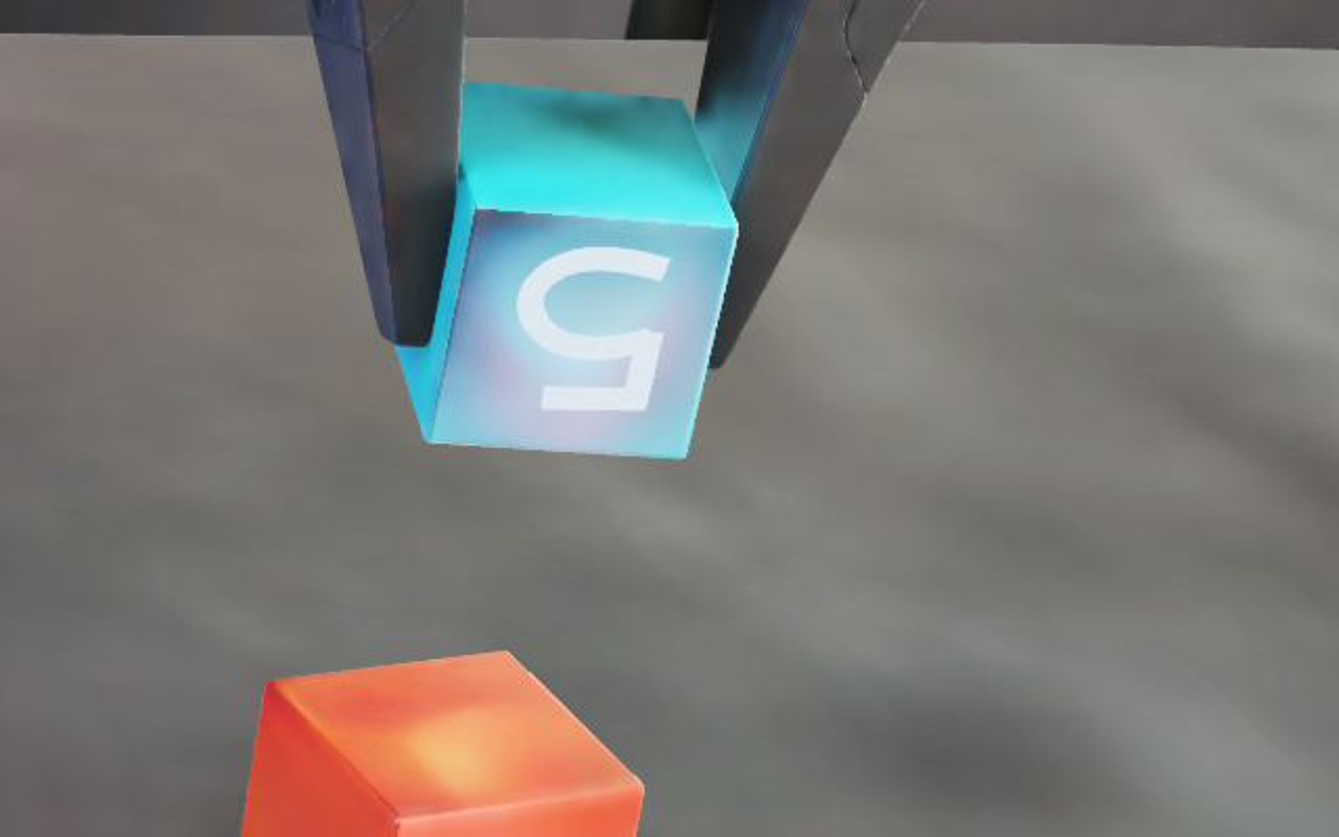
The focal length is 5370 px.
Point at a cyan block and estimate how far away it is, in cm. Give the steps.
Pixel: (614, 216)
Edge pixels: (530, 449), (612, 94)
Apparent span = √((612 − 530)² + (449 − 94)²) = 364 px
Physical span ≈ 4.2 cm
Depth = focal length × physical span ÷ apparent span = 5370 × 4.2 ÷ 364 = 62.0 cm
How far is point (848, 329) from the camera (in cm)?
74.6
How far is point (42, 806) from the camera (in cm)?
59.2
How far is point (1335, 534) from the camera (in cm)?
71.2
